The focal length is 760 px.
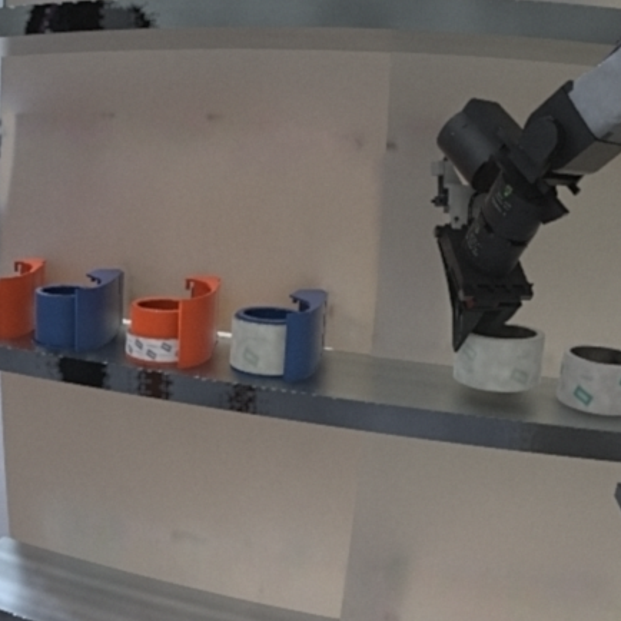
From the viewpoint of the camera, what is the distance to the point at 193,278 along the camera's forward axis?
3.012ft

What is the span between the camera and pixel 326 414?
763 millimetres

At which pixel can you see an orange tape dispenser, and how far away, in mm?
[170,318], 809 mm

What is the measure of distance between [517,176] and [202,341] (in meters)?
0.381

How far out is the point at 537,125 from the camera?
23.81 inches

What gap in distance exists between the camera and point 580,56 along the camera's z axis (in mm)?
729

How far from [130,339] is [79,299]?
0.251 ft

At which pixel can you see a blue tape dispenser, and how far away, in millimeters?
(302, 354), 796 millimeters

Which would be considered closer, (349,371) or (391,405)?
(391,405)

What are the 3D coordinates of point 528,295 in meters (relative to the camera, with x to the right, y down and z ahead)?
(0.218, -0.014, 0.735)

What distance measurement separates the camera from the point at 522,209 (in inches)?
25.65

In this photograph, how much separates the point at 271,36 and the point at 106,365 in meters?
0.400

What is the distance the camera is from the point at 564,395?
2.526 feet

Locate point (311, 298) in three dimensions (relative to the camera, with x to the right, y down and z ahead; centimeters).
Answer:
(0.1, -1.4, 85.9)

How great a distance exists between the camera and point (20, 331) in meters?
0.881

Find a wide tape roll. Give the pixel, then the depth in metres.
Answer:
[580,375], 0.749 metres

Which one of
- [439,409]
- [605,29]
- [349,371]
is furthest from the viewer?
[349,371]

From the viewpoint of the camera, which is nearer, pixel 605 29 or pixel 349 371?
pixel 605 29

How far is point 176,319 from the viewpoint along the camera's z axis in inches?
32.00

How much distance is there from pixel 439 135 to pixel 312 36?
0.573 ft
